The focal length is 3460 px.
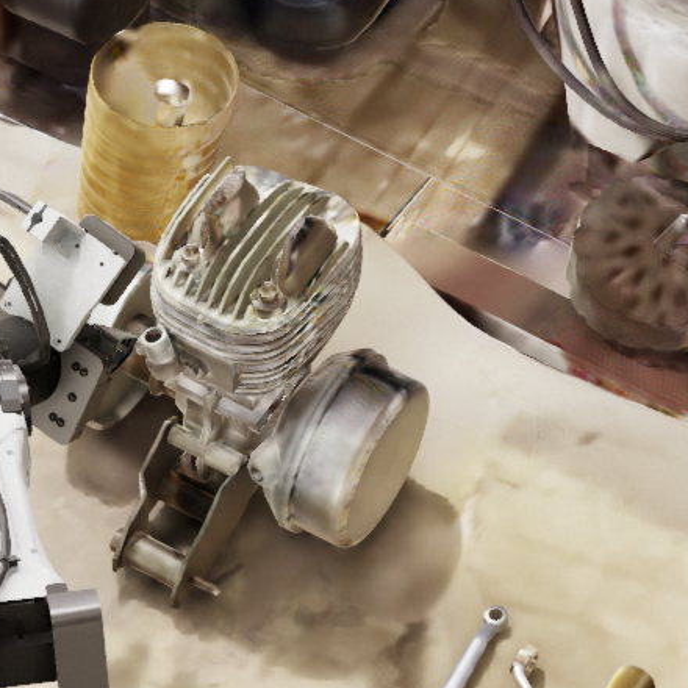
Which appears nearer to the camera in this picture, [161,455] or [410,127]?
[161,455]

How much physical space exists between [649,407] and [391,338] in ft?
0.677

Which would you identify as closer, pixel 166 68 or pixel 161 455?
pixel 161 455

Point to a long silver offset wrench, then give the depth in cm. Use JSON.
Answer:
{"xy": [516, 668], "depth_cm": 228.9}

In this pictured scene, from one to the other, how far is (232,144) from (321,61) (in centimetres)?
11.9

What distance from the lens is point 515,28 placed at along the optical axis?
9.197ft

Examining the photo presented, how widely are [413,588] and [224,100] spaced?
1.264 feet

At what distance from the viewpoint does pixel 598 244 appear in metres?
2.567

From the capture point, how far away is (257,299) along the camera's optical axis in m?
2.197

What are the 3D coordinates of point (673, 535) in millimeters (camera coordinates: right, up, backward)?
(227, -132, -2393)

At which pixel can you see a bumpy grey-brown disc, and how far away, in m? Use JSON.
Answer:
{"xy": [663, 288], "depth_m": 2.551}

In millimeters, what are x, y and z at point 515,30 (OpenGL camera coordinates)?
(138, 254, -2802)

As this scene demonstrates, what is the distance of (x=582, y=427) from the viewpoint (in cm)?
245.1

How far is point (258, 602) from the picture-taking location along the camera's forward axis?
2329mm

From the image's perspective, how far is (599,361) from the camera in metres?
2.561

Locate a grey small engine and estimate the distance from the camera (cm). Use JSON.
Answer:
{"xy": [257, 405], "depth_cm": 227.9}

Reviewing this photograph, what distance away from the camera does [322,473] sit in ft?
7.471

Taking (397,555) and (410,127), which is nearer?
(397,555)

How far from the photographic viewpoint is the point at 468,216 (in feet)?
8.739

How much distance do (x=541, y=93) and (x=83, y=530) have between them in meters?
0.615
